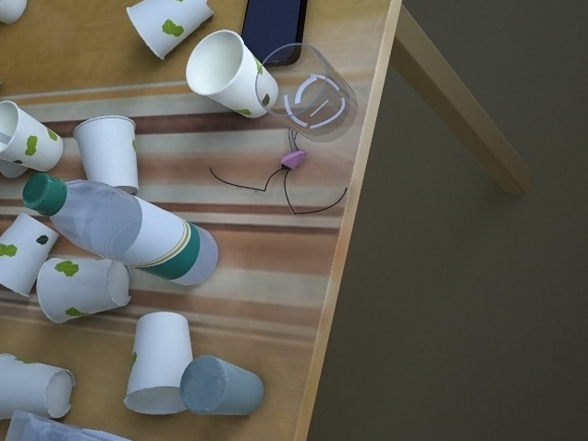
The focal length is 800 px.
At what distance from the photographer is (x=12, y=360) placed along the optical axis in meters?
0.879

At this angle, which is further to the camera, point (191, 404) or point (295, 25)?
point (295, 25)

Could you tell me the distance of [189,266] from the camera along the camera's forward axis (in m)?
0.793

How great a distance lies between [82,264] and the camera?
860mm

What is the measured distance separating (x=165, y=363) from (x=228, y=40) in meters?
0.335

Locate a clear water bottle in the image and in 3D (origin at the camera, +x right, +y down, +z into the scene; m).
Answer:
(163, 256), at (-0.125, 0.034, 0.759)

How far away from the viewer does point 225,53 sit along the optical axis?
2.774 feet

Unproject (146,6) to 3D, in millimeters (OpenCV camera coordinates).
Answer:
(-171, -248, 917)

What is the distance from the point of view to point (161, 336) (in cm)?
77.8

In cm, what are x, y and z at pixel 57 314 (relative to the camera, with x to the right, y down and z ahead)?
(-25.7, 10.3, 86.7)

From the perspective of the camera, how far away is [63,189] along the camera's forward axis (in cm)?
66.7

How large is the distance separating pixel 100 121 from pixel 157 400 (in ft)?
1.046

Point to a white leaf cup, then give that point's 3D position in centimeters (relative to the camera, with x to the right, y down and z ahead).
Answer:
(9, 378), at (-30.5, 16.9, 85.4)

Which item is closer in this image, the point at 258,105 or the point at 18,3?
the point at 258,105

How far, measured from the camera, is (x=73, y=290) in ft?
2.786

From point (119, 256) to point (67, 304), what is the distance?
163 mm

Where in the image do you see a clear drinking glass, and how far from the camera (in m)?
(325,99), 0.740 m

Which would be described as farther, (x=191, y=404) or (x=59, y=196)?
(x=191, y=404)

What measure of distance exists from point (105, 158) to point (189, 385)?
0.302 m

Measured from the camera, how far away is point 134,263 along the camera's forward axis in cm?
75.0
